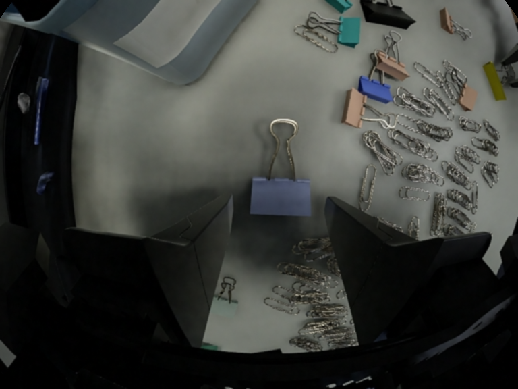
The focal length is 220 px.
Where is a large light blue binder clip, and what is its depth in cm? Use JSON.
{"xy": [262, 195], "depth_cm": 11.7}
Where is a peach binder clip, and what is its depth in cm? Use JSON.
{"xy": [349, 115], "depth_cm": 10.4}
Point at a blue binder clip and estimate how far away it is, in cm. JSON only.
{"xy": [367, 90], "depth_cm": 10.0}
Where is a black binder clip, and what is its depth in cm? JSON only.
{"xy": [394, 15], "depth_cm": 8.1}
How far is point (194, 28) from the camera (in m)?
0.063
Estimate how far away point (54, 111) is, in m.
0.112
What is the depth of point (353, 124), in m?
0.108
